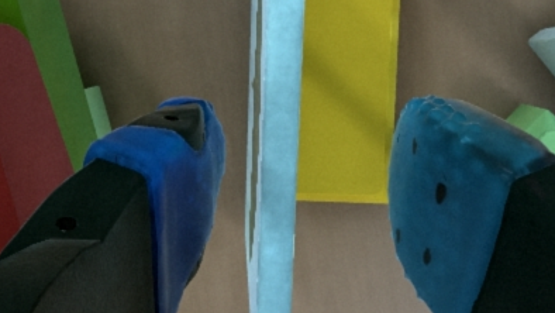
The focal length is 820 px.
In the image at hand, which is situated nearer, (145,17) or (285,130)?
(285,130)

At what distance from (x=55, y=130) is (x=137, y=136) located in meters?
0.083

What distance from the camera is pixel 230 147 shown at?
230 millimetres

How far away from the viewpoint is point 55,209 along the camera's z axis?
0.084m

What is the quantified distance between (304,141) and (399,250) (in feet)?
0.301

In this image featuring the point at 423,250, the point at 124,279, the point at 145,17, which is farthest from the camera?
the point at 145,17

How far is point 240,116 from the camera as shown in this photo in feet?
0.751

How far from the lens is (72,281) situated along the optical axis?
0.074 meters

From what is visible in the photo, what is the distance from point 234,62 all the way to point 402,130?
120mm

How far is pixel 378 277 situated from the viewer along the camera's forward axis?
0.236 m

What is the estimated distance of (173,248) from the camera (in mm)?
103

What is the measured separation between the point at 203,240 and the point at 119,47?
0.416 feet

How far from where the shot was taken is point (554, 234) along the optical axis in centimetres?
8.7

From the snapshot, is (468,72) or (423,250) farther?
(468,72)

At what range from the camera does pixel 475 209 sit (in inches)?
3.88

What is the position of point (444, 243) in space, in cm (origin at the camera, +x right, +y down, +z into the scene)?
(2.1, 1.1, 10.6)

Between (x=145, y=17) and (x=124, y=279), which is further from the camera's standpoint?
(x=145, y=17)

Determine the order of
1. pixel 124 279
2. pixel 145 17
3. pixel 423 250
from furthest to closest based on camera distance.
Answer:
pixel 145 17 > pixel 423 250 > pixel 124 279

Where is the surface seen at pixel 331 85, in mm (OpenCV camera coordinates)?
(13, -18, 204)

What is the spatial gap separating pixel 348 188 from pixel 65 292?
0.141 metres

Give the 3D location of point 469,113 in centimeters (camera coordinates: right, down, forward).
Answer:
(2.4, -0.5, 10.3)

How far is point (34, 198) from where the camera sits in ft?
0.475

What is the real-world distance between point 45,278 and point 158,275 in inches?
1.21
